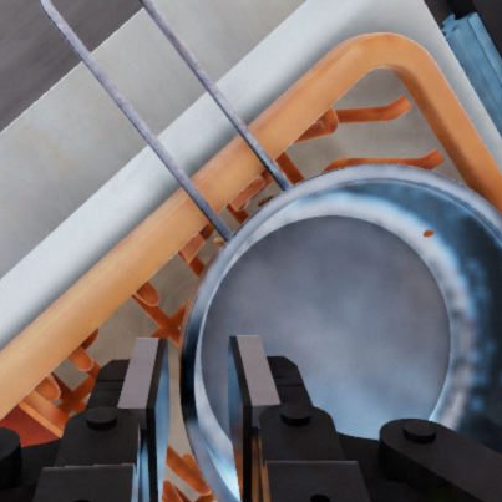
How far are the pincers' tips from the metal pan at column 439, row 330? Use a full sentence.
The straight-line distance between the gripper tips and the metal pan is 3.5 inches.

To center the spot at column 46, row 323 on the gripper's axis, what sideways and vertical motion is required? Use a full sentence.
The alignment correction needed for the spot at column 46, row 323 in the gripper's own frame is 1.3 inches left and 0.5 inches up.

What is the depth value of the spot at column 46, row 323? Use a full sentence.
The distance between the lens and the spot at column 46, row 323 is 6.2 inches.

